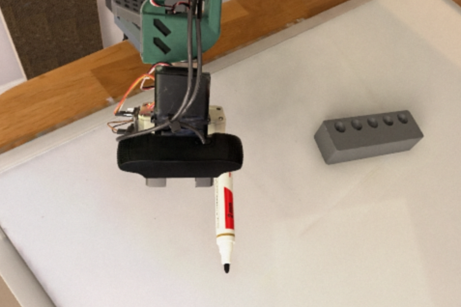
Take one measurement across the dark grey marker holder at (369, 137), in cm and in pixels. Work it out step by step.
Real size ≈ 5.8 cm
Edge pixels: (365, 115), (372, 157)
Apparent size = √((372 − 365)² + (157 − 115)²) = 43 px
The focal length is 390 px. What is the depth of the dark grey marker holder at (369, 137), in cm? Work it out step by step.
Distance from the camera = focal length × real size / apparent size = 390 × 5.8 / 43 = 52.6 cm
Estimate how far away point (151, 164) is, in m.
0.287
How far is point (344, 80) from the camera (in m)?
0.611
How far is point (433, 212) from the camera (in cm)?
52.2
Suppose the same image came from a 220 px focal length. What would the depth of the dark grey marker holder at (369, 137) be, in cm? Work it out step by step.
Distance from the camera = focal length × real size / apparent size = 220 × 5.8 / 43 = 29.7 cm
